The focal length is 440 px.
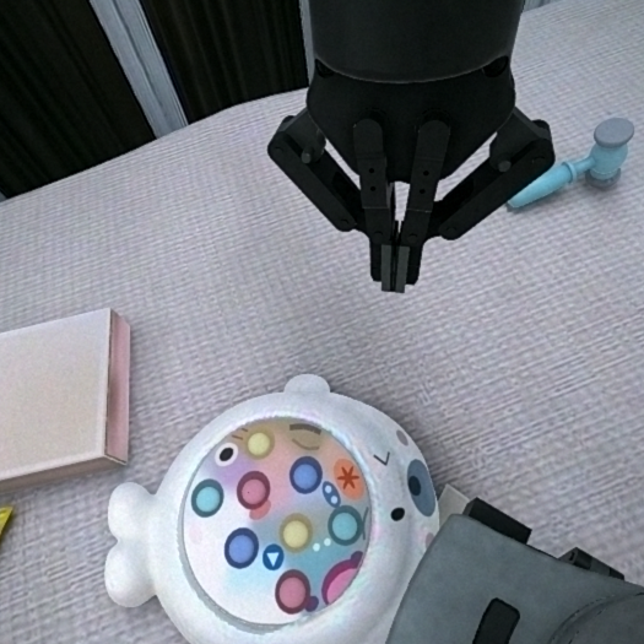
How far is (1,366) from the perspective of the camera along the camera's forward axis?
16.72 inches

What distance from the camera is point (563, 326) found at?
427mm

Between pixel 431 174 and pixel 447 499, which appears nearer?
pixel 431 174

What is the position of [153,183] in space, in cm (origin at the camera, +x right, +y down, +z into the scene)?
(-22.6, -18.6, 59.0)

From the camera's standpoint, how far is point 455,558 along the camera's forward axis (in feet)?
0.553

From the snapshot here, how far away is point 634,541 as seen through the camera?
33.6cm

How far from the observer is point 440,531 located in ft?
0.588

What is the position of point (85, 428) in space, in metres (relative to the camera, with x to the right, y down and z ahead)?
(-0.209, 0.094, 0.383)

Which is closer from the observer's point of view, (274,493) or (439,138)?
(439,138)

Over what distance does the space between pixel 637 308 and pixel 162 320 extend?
478 millimetres

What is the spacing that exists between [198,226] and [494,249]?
347mm

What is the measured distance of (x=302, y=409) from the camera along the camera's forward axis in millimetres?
362

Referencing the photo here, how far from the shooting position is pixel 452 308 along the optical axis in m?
0.449

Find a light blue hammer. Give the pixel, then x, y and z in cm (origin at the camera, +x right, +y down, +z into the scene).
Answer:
(613,134), at (28.7, -18.4, 44.3)

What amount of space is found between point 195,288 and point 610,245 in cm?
44.4

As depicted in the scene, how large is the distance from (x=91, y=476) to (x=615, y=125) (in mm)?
609

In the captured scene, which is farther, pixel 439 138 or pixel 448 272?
pixel 448 272

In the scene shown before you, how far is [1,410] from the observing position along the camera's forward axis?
1.315 ft
